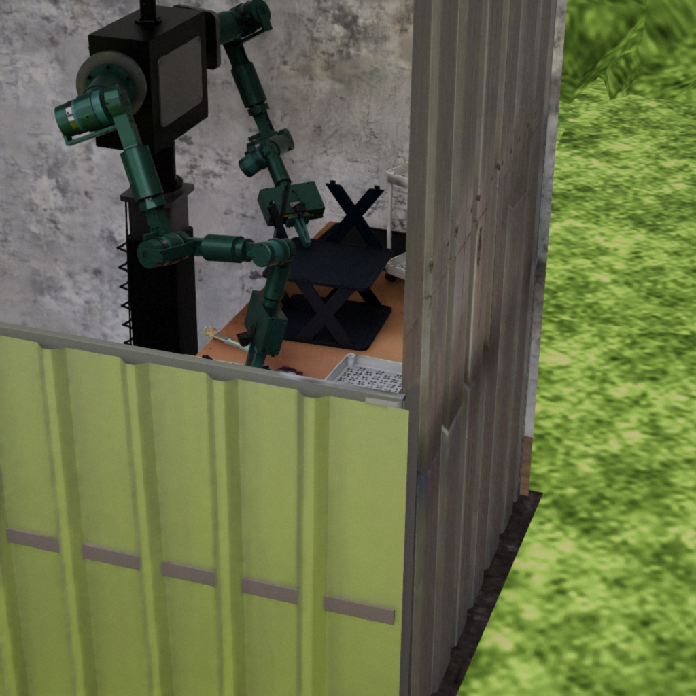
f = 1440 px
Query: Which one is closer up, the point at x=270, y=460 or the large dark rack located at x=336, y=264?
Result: The point at x=270, y=460
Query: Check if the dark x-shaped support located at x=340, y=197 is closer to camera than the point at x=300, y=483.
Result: No
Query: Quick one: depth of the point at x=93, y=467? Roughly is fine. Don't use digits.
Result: Three hundred nine centimetres
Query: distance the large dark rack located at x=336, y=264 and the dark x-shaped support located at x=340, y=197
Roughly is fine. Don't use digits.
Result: Eighteen centimetres
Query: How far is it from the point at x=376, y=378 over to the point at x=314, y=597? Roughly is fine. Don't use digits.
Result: Fifty-five centimetres
